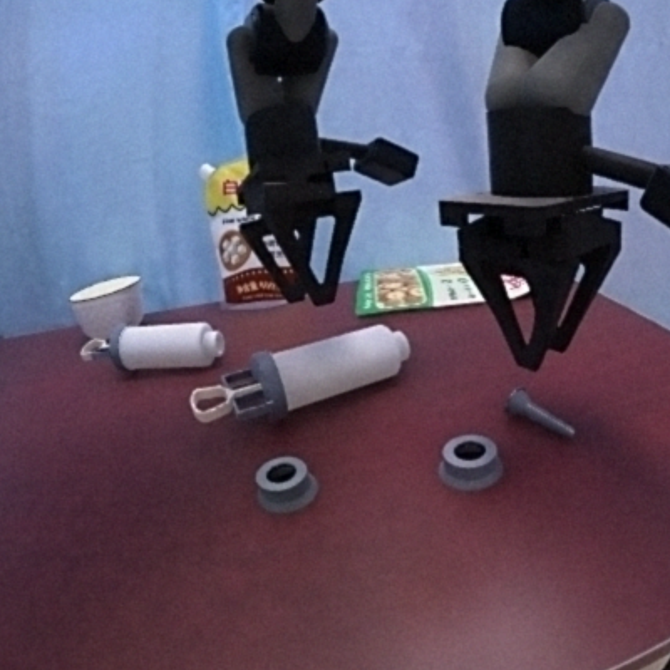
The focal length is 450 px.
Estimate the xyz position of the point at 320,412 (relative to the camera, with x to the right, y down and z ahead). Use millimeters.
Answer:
(-12, 59, 340)

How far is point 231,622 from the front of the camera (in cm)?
17.7

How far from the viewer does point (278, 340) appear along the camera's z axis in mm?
492

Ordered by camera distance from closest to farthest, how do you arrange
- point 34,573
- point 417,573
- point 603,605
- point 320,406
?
point 603,605 → point 417,573 → point 34,573 → point 320,406

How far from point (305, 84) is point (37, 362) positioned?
0.529 m

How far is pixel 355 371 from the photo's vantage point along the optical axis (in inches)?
13.36

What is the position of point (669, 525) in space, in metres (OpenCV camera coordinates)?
(0.157, 0.101, 0.162)

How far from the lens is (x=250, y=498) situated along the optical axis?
0.853 ft

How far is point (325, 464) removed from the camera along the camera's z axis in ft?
0.917

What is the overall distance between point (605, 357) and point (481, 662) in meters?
0.284

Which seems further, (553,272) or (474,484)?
(474,484)

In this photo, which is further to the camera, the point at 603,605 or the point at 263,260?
the point at 263,260

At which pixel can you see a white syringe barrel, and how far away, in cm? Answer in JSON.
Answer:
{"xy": [330, 371], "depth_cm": 33.2}

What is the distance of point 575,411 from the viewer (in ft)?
0.895

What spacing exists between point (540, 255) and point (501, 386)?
0.530 feet

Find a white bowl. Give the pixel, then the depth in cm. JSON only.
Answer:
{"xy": [111, 302], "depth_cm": 55.9}

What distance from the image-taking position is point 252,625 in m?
0.175

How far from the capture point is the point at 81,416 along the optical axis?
38.9 cm

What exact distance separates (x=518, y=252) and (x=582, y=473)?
13.3cm

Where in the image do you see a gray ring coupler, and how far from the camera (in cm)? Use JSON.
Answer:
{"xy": [454, 469], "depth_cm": 23.4}
